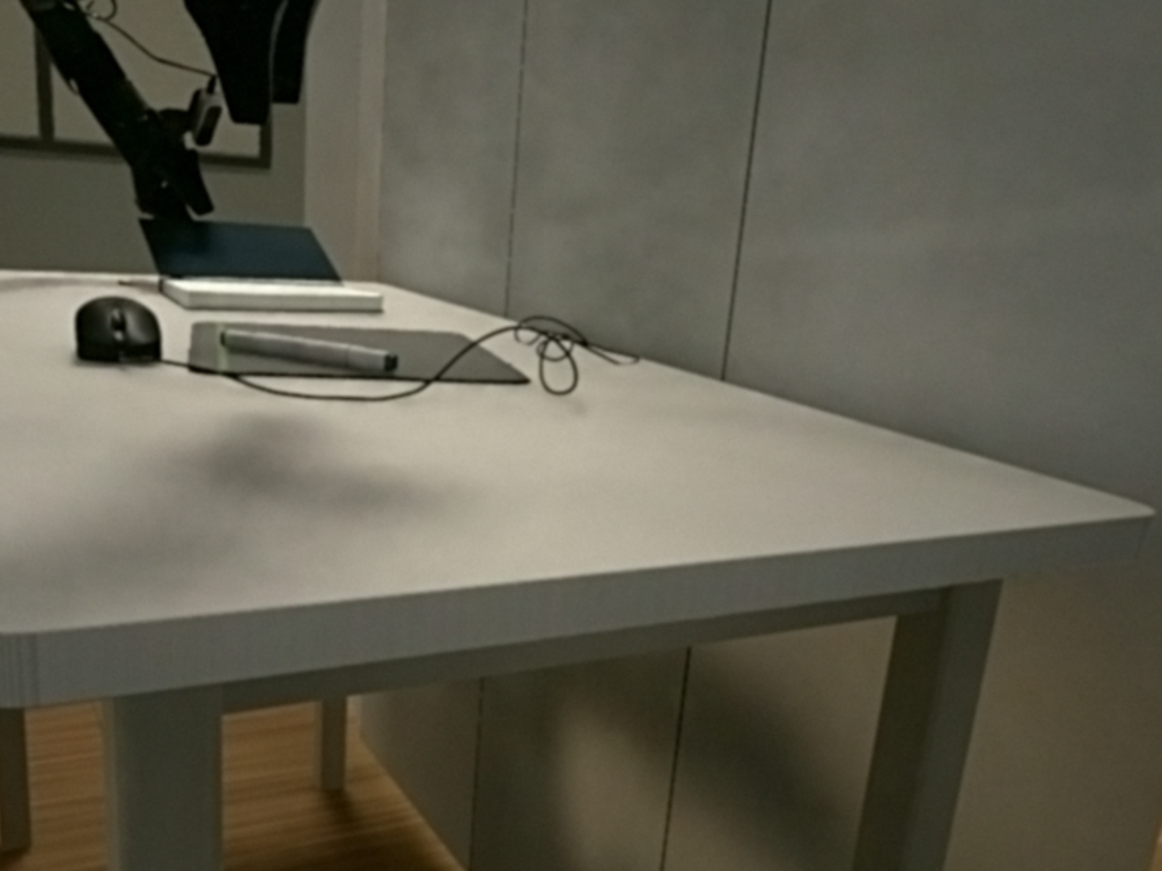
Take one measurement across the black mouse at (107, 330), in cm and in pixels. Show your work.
Physical span ≈ 5.8 cm
Endpoints: (74, 330), (159, 330)
Span in the image = 159 − 74 = 85 px
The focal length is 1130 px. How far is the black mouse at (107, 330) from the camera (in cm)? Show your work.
Depth = focal length × physical span ÷ span in the image = 1130 × 5.8 ÷ 85 = 77.1 cm
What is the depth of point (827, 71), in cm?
82.1
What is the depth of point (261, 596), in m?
0.386
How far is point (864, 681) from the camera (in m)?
0.834
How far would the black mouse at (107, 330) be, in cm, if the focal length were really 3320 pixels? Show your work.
Depth = focal length × physical span ÷ span in the image = 3320 × 5.8 ÷ 85 = 226.5 cm
